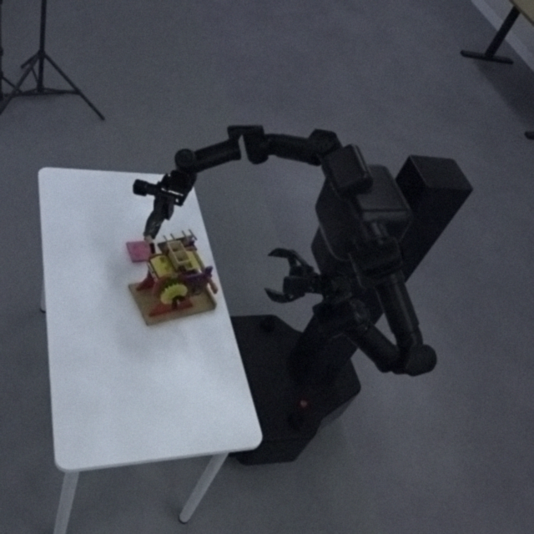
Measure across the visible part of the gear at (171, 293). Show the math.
Physical span ≈ 8.3 cm
Edge pixels: (161, 300), (184, 286)
Span in pixels = √((184 - 161)² + (300 - 286)²) = 27 px
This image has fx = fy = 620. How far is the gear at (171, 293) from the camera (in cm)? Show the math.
Depth = focal length × physical span / span in pixels = 620 × 8.3 / 27 = 190.6 cm
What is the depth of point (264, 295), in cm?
331.6
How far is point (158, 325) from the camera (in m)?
2.016
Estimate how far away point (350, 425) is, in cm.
293.6
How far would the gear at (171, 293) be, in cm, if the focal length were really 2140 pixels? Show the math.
Depth = focal length × physical span / span in pixels = 2140 × 8.3 / 27 = 657.9 cm
